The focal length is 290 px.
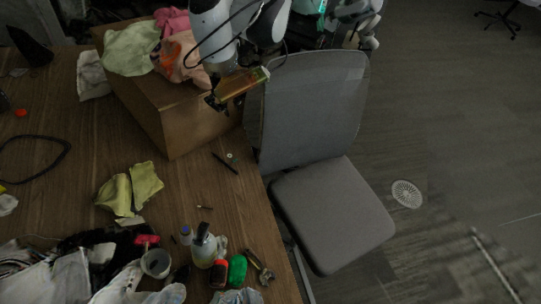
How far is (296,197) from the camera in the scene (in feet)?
3.92

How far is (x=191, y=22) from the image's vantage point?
2.004 ft

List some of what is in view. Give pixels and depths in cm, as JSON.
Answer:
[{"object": "wrench", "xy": [248, 255], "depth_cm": 89.2}, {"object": "pale green cloth", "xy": [129, 57], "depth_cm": 92.2}, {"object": "yellow cloth", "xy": [118, 205], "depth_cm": 87.8}, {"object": "black wedge", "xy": [21, 38], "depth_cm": 110.1}]

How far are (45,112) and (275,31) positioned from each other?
976mm

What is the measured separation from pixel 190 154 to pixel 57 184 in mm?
425

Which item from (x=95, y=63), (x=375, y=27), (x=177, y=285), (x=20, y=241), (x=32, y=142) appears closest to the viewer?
(x=177, y=285)

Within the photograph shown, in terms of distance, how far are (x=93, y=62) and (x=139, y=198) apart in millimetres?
727

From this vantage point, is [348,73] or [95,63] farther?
[95,63]

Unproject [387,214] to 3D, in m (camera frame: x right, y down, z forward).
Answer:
(0.495, 0.266, 1.230)

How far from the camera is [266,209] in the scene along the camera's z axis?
101.0 cm

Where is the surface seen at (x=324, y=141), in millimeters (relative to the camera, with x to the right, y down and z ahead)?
(217, -43, 1179)

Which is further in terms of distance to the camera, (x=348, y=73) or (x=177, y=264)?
(x=348, y=73)

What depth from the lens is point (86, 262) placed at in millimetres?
777

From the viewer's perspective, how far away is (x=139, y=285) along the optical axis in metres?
0.81

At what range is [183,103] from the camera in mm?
890

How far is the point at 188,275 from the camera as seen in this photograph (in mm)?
829

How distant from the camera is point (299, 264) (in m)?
1.50

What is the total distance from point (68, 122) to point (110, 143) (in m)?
0.19
